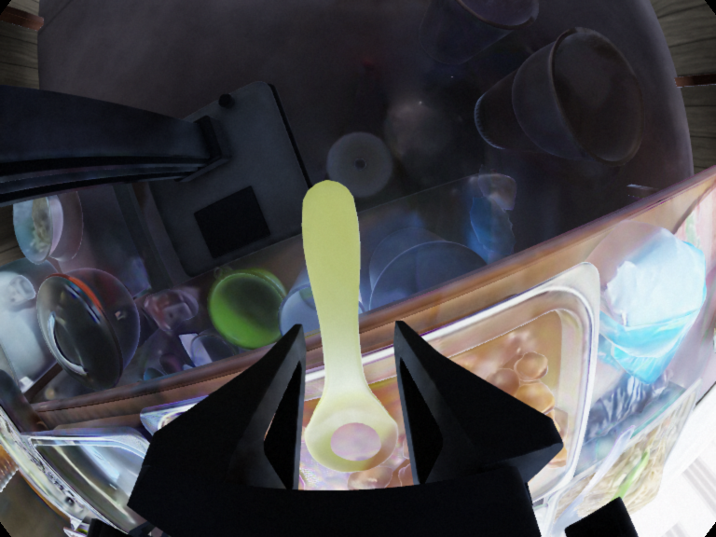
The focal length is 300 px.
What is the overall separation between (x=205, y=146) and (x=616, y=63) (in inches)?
41.35

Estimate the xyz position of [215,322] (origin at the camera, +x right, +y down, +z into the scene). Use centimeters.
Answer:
(-35.1, 13.2, 68.3)

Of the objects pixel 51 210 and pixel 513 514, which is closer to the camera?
pixel 513 514

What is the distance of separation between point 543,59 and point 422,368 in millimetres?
701

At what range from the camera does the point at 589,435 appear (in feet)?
0.837

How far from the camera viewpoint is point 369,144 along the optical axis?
0.930m

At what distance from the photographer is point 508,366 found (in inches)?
6.72

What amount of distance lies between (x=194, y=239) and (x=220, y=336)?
12.15 inches

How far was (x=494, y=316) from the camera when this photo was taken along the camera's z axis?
0.139 metres

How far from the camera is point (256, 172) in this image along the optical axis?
0.763 m

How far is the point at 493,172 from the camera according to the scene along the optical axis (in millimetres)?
651

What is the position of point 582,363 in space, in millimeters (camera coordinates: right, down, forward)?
(149, 63, 156)

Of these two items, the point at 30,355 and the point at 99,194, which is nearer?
the point at 30,355

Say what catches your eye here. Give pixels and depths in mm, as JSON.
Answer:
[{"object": "green chilli", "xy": [633, 472], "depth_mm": 205}, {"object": "yellow-green spoon", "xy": [320, 207], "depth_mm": 92}, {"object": "pot lid", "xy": [72, 321], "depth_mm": 411}, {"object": "dark round container", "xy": [603, 113], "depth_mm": 559}]

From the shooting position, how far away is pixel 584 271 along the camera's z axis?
136mm

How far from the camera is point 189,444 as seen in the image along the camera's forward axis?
4.3cm

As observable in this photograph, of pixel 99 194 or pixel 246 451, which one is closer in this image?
pixel 246 451

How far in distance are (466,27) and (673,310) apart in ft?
2.562
